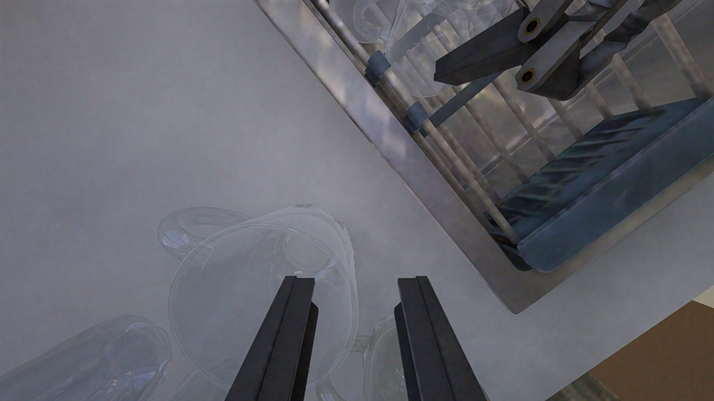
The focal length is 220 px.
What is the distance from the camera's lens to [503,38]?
0.107 metres

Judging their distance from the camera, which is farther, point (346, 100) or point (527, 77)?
point (346, 100)

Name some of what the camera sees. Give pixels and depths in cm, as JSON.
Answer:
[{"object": "steel sink", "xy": [419, 175], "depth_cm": 16.5}]

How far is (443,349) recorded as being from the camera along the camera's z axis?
0.213ft

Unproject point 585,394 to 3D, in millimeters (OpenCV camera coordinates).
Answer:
(306, 259, 294)

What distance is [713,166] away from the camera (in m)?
0.164

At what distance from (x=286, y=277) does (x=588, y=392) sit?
0.456m

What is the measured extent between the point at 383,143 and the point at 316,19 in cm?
9.6

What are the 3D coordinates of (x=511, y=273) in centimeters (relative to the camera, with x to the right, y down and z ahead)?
(12.3, 5.8, 17.5)

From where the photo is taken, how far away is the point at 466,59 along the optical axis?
12.5cm

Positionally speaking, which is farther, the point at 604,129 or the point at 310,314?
the point at 604,129

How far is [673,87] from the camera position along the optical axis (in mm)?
225

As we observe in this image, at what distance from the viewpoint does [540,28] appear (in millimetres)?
89

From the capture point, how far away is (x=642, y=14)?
0.084 m

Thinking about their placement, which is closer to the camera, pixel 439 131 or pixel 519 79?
pixel 519 79

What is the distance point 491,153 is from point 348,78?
0.302 meters

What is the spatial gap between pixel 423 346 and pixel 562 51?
11.8 cm

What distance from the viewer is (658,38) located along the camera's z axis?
32.6cm
